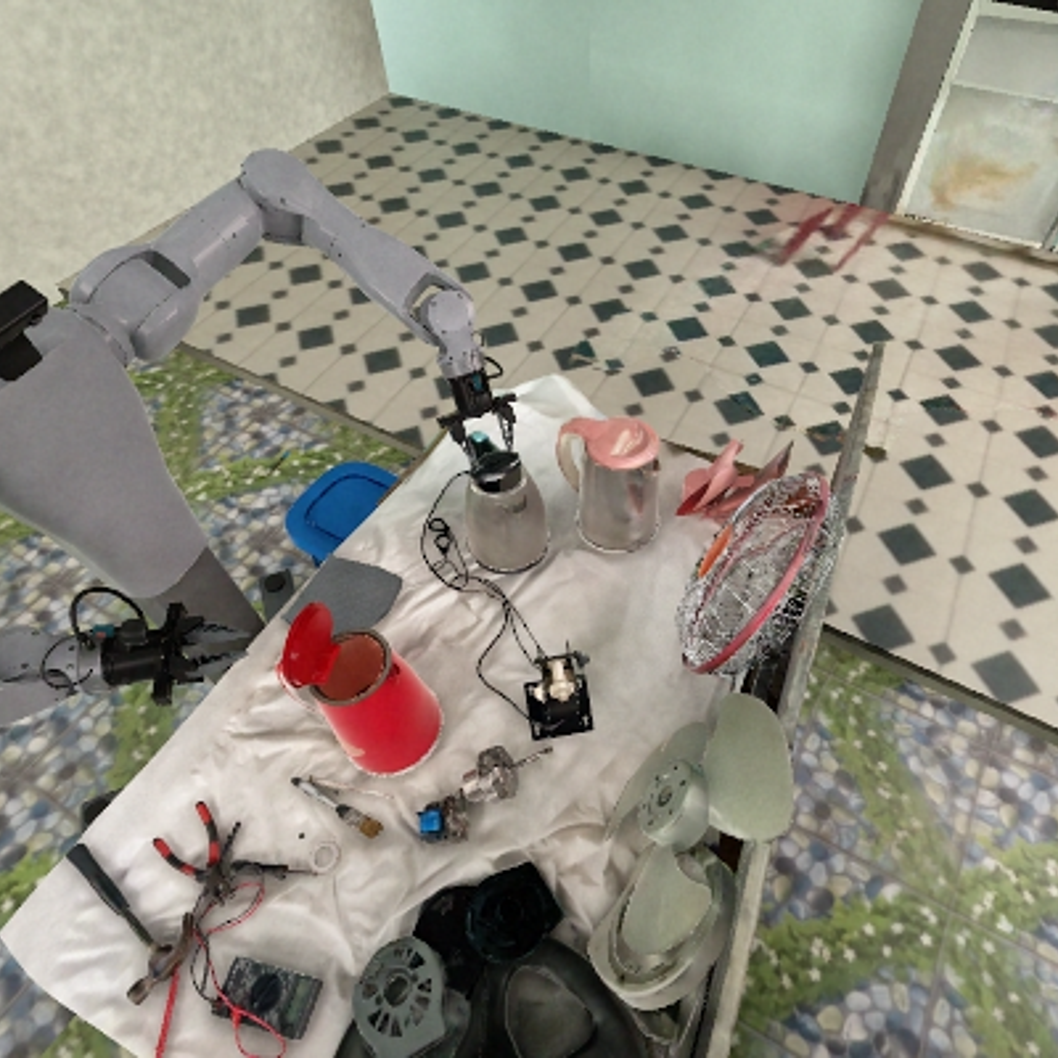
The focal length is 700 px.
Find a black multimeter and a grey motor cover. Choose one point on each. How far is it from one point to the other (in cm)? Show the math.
Black multimeter: pixel (257, 993), depth: about 95.7 cm
Grey motor cover: pixel (440, 1024), depth: about 90.6 cm
Gap across the image: about 25.9 cm
Depth gap = 95.7 - 90.6 = 5.1 cm
Distance = sqrt(gap across the image^2 + depth gap^2) = sqrt(25.9^2 + 5.1^2) = 26.4 cm
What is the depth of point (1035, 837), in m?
1.71
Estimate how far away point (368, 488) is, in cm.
193.0
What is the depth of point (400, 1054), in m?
0.90
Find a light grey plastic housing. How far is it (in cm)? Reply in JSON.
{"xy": [665, 982], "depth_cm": 83.7}
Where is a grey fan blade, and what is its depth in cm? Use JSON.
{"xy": [747, 810], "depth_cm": 88.0}
